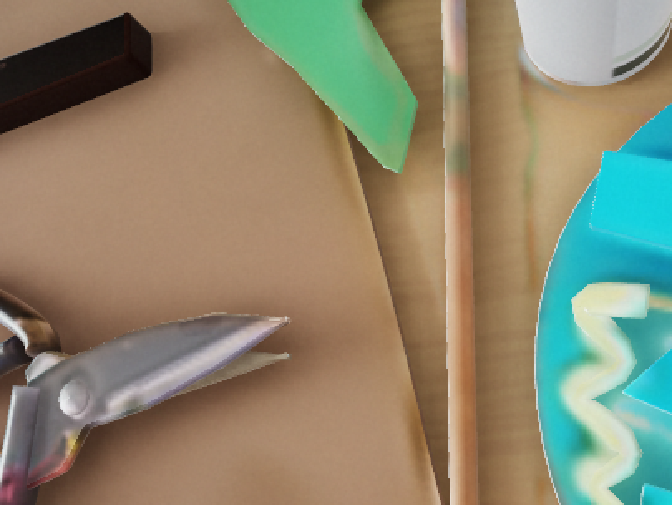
**What depth does the camera see point <616, 357> at? Use millimetres. Tell me briefly.**
Close to 139 mm.

**Along the viewing direction, how far away is the scissors near <60, 391>? Use millimetres. Tell me briefly.**
Around 174 mm.

**Where along the depth axis is the wooden stick near <457, 200>, counting from the camera? Use millimetres. Answer in a sentence.**
Its depth is about 166 mm.

**What is the true 3D distance from point <400, 108> to the wooden stick near <457, 200>? Use millimetres. Tell me briefly.**
Approximately 26 mm.

**Checking: how far is point <392, 351> from my camera right now? Use millimetres. Tell me briefly.**
163 mm or so.

**Does point <113, 210> lie beyond 400 mm of the camera?**
no

**I want to know how far point <380, 386> is from the scissors near <60, 391>. Use millimetres. Tell me briefly.**
Estimated: 78 mm.

